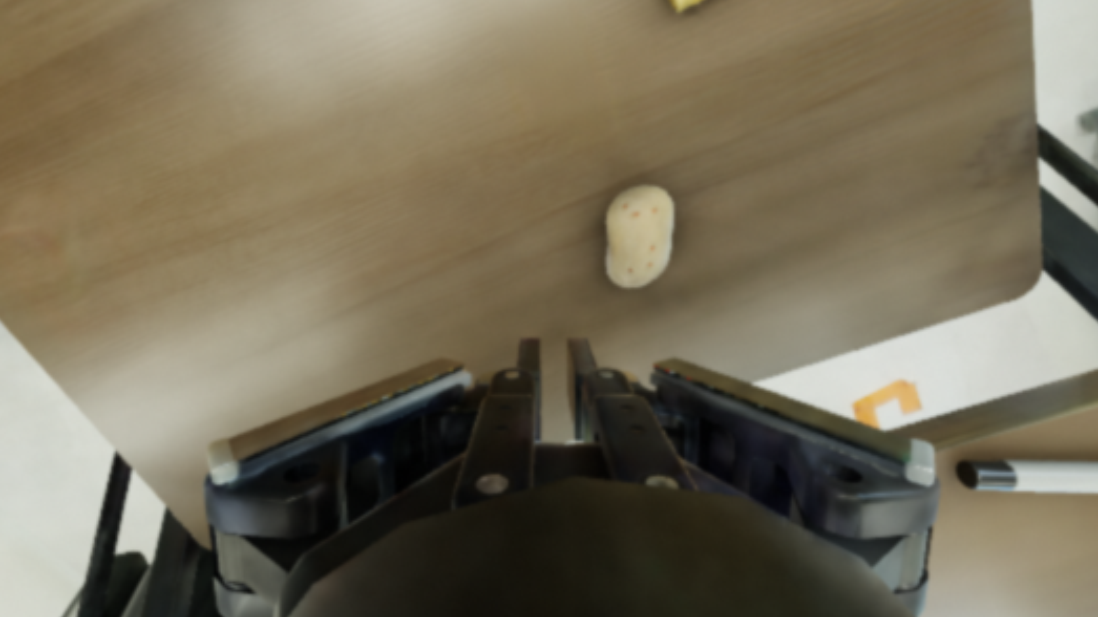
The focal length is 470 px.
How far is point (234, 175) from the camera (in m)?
0.274
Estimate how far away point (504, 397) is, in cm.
10.5
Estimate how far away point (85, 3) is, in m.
0.243
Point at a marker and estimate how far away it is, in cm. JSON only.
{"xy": [1019, 473], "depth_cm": 17.3}
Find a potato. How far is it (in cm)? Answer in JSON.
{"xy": [630, 233], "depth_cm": 25.0}
